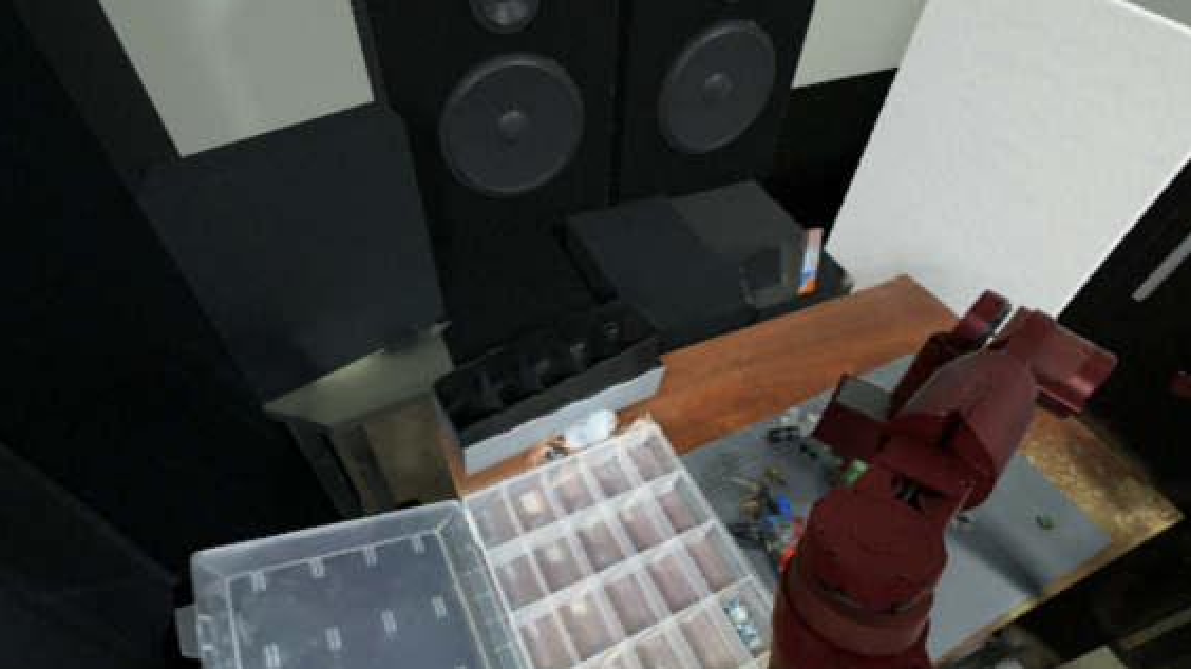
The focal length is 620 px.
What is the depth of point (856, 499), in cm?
33.3
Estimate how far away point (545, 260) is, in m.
1.07
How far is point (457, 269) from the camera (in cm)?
104.2
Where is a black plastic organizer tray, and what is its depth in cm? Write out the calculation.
Pixel: (533, 387)
Edge pixels: (441, 430), (660, 334)
Size in the image = sqrt((660 - 441)**2 + (430 - 334)**2) = 239 px
True size ~ 28.2 cm
Depth = focal length * true size / size in the image = 620 * 28.2 / 239 = 73.2 cm
